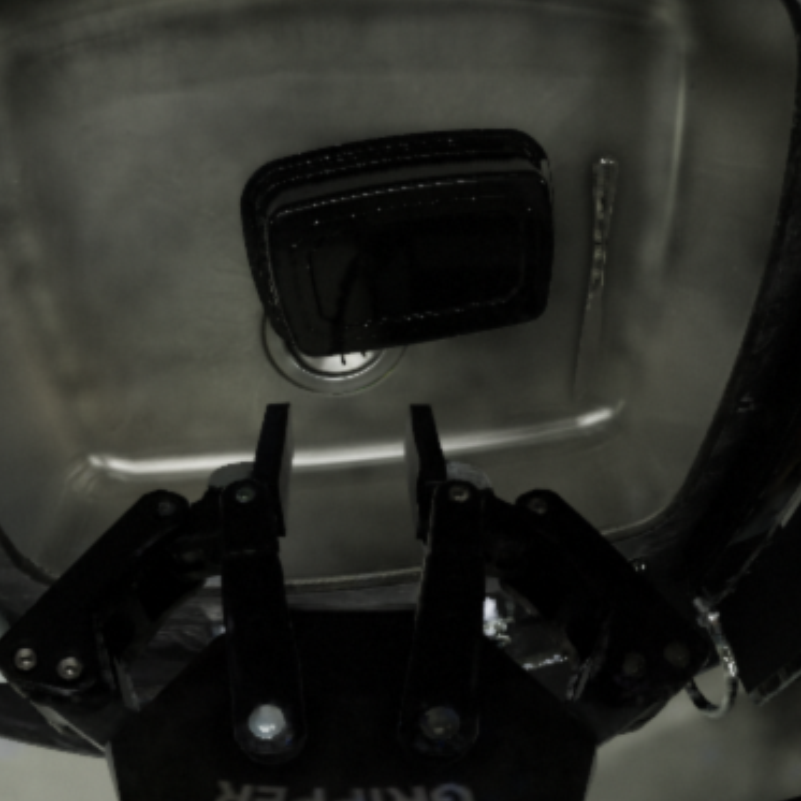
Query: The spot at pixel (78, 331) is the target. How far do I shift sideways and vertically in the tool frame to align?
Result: The in-plane displacement from the gripper axis to the spot at pixel (78, 331) amounts to 0.21 m left and 0.06 m down.
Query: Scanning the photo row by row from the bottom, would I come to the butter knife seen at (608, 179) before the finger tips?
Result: No.
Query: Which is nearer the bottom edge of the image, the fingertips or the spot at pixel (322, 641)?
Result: The spot at pixel (322, 641) is closer to the bottom edge than the fingertips.
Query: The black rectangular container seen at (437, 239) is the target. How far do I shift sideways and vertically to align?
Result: That's 0.06 m right and 0.01 m up.
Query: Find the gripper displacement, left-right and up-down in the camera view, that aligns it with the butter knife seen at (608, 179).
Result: Needs 0.20 m right and 0.06 m up to point at the butter knife seen at (608, 179).
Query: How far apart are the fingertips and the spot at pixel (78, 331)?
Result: Something like 0.30 m.
